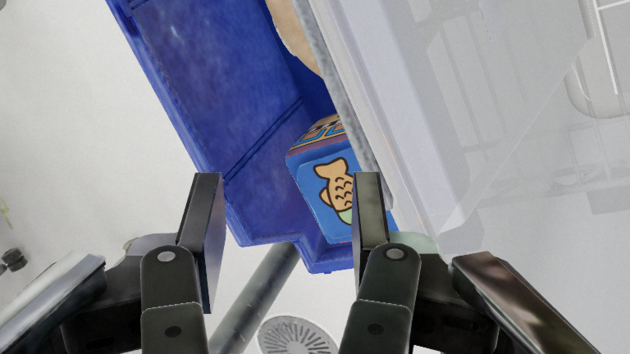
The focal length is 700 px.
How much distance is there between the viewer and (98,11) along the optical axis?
1.472 meters

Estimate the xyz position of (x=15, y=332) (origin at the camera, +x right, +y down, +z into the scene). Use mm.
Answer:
(-57, 30, 134)

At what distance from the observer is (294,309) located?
1.736 m

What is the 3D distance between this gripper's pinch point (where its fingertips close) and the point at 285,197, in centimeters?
31.4

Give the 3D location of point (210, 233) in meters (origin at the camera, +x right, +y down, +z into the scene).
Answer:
(-0.026, 0.014, 0.176)

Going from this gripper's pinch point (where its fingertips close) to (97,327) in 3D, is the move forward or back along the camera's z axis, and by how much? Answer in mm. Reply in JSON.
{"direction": "back", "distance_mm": 51}

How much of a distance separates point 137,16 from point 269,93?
13.0cm

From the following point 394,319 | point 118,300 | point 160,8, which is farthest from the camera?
point 160,8

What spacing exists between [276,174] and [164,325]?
15.02 inches

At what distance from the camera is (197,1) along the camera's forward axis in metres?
0.468

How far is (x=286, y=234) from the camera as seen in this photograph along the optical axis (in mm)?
512

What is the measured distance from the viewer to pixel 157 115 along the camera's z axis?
61.60 inches

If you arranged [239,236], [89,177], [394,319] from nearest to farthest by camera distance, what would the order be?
[394,319] < [239,236] < [89,177]

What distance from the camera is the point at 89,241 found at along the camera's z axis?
1.873m

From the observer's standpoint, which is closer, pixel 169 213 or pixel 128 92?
pixel 128 92

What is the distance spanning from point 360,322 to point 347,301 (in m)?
1.551

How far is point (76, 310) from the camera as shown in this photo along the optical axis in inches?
5.78

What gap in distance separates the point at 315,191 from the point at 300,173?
0.053 feet

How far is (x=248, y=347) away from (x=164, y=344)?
180.4 centimetres

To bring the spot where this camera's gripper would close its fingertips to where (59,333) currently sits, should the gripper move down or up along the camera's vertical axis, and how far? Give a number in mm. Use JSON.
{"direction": "down", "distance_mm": 29}

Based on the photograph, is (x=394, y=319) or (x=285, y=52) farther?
(x=285, y=52)

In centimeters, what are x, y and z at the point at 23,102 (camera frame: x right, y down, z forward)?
(-70.0, -18.0, 168.6)

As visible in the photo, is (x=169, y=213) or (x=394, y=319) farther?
(x=169, y=213)

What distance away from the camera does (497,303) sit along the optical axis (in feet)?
0.464

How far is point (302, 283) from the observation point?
1681 mm

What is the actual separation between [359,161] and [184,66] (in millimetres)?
222

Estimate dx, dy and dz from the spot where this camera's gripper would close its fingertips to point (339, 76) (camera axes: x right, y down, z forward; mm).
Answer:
(16, -42, 40)
